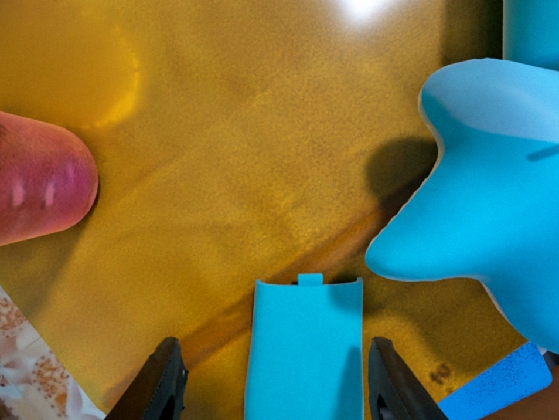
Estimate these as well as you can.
What distance separates the surface at column 533, row 62 from the camera?
Around 0.091 metres

I need to know which is nearer the camera, the surface at column 162, row 370 or the blue battery cover seen at column 300, row 361.
The surface at column 162, row 370

Estimate, in the real 3D scene, the distance from the surface at column 336, row 382 to the blue battery cover seen at column 300, row 361.
Around 0.014 metres

